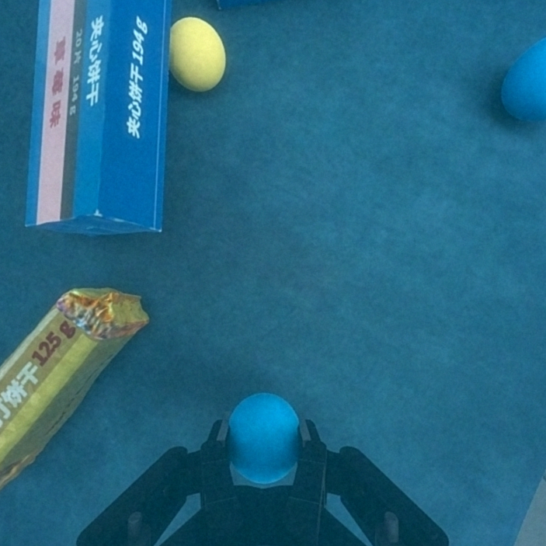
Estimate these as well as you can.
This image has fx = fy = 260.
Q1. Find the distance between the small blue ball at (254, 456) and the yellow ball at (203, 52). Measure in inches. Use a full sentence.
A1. The vector from the small blue ball at (254, 456) to the yellow ball at (203, 52) has a length of 11.2 inches.

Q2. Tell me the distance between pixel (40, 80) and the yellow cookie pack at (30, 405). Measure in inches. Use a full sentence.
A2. As the crow flies, pixel (40, 80) to the yellow cookie pack at (30, 405) is 9.2 inches.

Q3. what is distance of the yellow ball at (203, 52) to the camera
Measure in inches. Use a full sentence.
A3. The yellow ball at (203, 52) appears at a camera distance of 7.9 inches.

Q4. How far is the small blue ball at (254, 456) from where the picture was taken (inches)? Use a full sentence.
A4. Measured from the camera, the small blue ball at (254, 456) is 6.2 inches away.

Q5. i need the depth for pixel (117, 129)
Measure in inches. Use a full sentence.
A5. Pixel (117, 129) appears at a camera distance of 6.4 inches.

